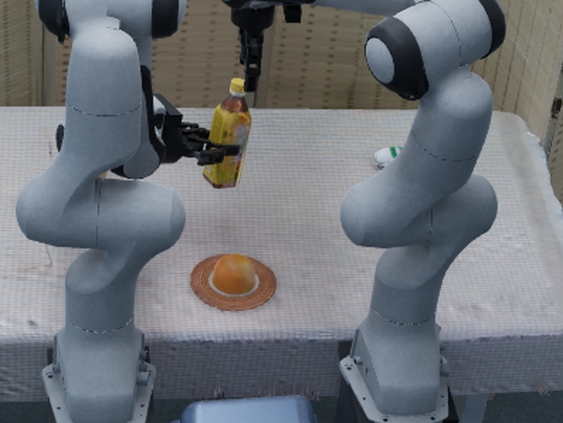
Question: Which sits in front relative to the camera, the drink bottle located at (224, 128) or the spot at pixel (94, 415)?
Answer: the spot at pixel (94, 415)

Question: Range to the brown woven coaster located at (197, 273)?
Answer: 2.80 m

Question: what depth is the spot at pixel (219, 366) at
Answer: 2.72 m

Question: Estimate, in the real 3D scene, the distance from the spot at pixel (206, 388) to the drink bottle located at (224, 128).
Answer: 0.47 m

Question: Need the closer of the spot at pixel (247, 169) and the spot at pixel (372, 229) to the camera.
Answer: the spot at pixel (372, 229)

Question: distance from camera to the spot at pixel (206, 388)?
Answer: 2.75 m

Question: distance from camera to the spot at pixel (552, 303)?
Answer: 2.83 m

